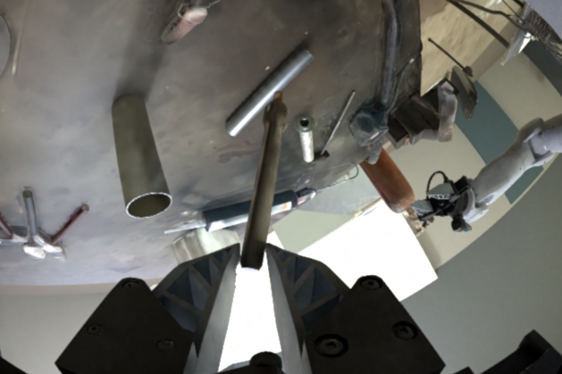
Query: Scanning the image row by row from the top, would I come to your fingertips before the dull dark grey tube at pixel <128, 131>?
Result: No
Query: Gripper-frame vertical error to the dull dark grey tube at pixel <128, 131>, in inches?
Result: 2.2 inches up
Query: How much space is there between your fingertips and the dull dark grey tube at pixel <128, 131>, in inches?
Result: About 6.6 inches
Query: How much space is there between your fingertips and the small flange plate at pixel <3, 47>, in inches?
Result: About 10.3 inches
